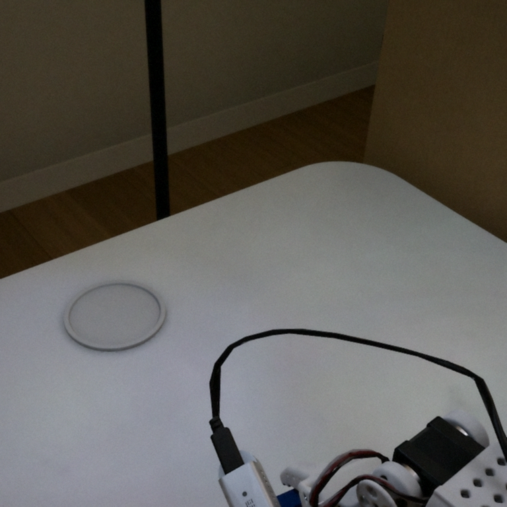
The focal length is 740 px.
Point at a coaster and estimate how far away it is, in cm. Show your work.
Position in the image: (93, 307)
Endpoints: (63, 315), (165, 315)
Apparent span = 165 − 63 = 102 px
True span ≈ 10.0 cm
Distance from the camera = focal length × true span / apparent span = 740 × 10.0 / 102 = 72.5 cm
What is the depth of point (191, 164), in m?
2.38
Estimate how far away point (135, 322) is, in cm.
72.6
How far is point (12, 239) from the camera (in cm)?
204.1
